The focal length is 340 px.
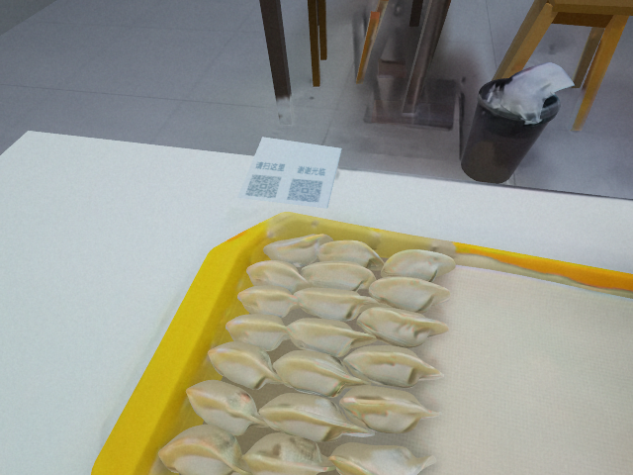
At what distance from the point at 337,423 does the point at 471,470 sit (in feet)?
0.286

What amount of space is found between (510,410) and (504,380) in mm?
18

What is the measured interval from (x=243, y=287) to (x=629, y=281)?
0.296 meters

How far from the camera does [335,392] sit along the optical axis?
22.0 cm

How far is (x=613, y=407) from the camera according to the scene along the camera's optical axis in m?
0.219

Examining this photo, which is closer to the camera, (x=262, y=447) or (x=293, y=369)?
(x=262, y=447)

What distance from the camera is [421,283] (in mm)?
244

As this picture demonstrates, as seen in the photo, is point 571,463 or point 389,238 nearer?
point 571,463

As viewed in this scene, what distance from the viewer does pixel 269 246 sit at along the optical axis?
28.5 centimetres

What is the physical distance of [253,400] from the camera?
22.8 cm

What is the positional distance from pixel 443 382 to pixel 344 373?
0.239 ft

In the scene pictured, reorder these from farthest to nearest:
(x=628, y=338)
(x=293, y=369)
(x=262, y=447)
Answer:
(x=628, y=338)
(x=293, y=369)
(x=262, y=447)

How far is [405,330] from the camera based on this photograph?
0.768ft

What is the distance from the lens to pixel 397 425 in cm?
20.4

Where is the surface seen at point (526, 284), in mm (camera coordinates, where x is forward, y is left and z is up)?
(264, -164, -37)

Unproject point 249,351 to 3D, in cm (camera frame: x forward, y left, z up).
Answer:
(22.8, 4.5, -7.7)

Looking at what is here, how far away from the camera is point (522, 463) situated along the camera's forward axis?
20.4 cm

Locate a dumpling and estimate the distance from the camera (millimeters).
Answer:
[278,413], 204 millimeters
